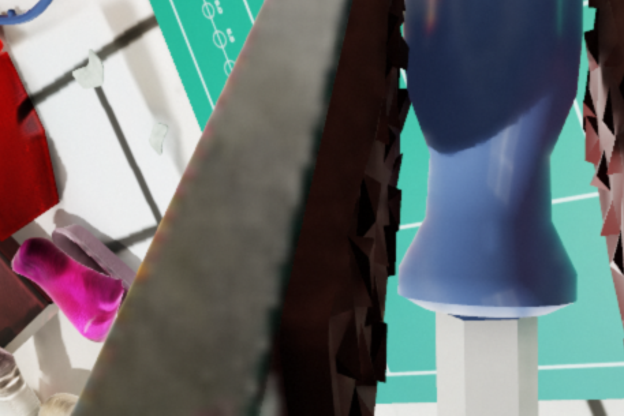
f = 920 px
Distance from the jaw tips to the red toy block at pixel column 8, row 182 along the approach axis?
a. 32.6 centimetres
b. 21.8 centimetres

b.

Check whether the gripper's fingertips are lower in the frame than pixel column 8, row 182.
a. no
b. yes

a.

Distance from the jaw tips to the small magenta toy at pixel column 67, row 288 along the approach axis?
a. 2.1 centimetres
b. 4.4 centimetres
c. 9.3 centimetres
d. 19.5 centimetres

d.

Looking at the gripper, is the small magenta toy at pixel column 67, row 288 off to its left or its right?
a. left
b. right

a.

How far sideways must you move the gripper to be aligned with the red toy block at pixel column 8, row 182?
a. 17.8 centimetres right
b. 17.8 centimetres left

b.

